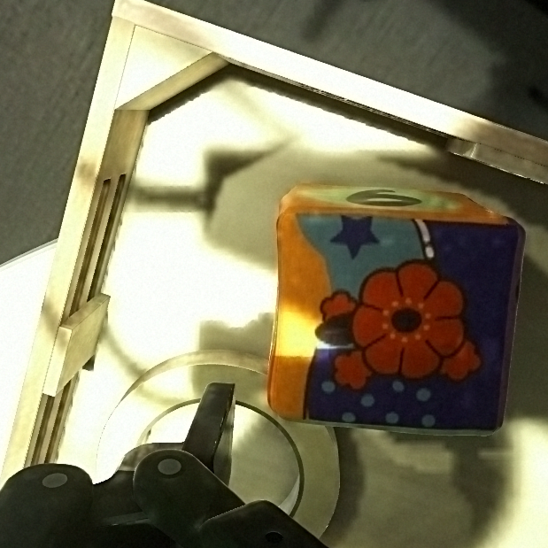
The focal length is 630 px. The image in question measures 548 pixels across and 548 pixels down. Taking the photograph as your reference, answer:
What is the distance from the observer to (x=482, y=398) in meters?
0.21

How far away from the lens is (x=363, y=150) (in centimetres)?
26.9

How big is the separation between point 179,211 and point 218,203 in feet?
0.06

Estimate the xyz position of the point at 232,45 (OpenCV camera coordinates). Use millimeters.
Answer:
(-14, -78, 214)

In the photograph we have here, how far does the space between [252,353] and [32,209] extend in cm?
85.1

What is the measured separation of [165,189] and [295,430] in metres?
0.12

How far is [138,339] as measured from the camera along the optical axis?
0.971 feet

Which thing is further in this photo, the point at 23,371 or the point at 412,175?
the point at 23,371

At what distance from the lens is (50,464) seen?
110 mm

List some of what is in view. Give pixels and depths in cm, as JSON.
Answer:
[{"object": "colourful cube", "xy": [407, 289], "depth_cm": 20.3}]

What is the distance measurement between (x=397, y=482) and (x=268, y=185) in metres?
0.16

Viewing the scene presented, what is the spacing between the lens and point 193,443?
0.12 m

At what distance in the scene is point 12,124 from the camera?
39.63 inches

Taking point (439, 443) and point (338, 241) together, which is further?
point (439, 443)

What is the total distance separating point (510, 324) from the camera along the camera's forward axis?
8.11 inches

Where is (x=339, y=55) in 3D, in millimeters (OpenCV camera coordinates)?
(99, -332, 955)

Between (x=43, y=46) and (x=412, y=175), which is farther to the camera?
(x=43, y=46)

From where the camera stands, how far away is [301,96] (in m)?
0.27
